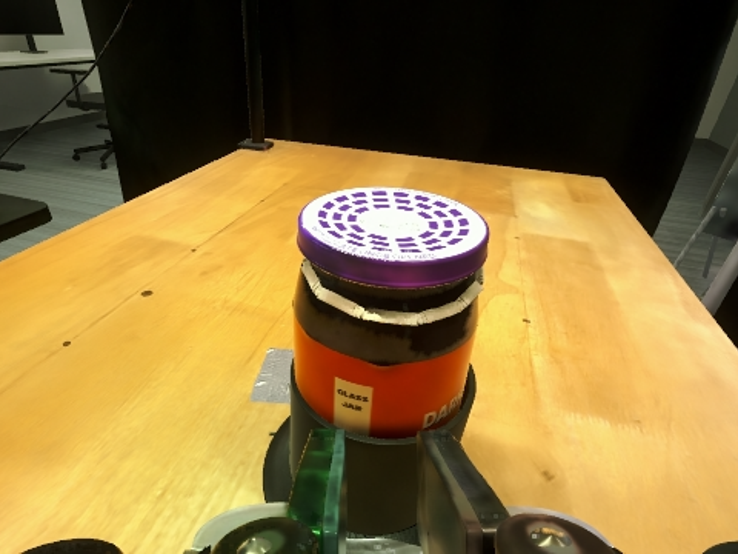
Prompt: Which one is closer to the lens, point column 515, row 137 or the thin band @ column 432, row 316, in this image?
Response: The thin band @ column 432, row 316 is the nearer one.

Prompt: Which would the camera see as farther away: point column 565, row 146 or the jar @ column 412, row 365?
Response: Point column 565, row 146 is more distant.

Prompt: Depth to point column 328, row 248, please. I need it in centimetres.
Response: The camera is 12.7 cm from point column 328, row 248.

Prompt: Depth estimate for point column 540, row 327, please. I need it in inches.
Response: I'd estimate 13.2 in.

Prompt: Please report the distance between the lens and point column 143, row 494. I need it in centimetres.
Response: The camera is 19.5 cm from point column 143, row 494.

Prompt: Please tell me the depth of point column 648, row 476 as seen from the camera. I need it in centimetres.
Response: It's 22.7 cm away.

